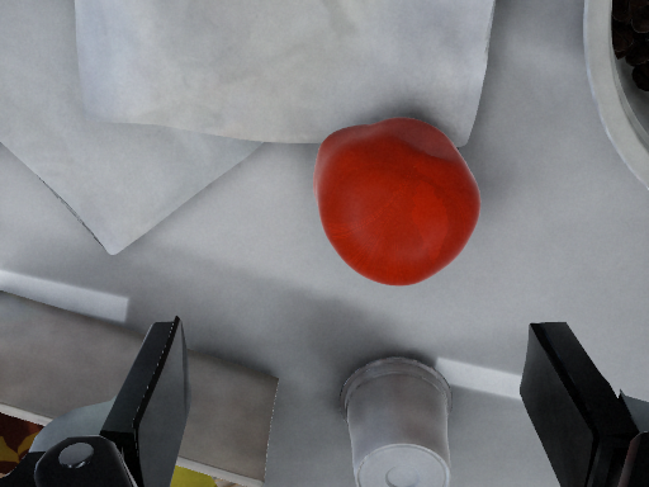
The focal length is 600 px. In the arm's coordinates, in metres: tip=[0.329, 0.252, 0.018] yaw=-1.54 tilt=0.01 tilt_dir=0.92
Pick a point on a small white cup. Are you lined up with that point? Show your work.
Small white cup: pixel (397, 412)
Where the gripper would land: (350, 247)
Error right in the picture ≈ 0.021 m
Error up in the picture ≈ -0.079 m
Picture right, in the arm's axes = (cos(yaw), sin(yaw)) = (cos(-1.54), sin(-1.54)) = (0.031, -1.000)
Picture up, in the arm's axes = (-sin(yaw), cos(yaw)) = (1.000, 0.031)
Move = error right × picture right + error up × picture up = 0.021 × (0.031, -1.000) + (-0.079) × (1.000, 0.031) = (-0.078, -0.023) m
New position = tip + move = (0.329, 0.252) + (-0.078, -0.023) = (0.251, 0.229) m
Length of the move = √((-0.078)² + (-0.023)²) = 0.081 m
Lined up (within 0.02 m)? 0.081 ≥ 0.02, so no
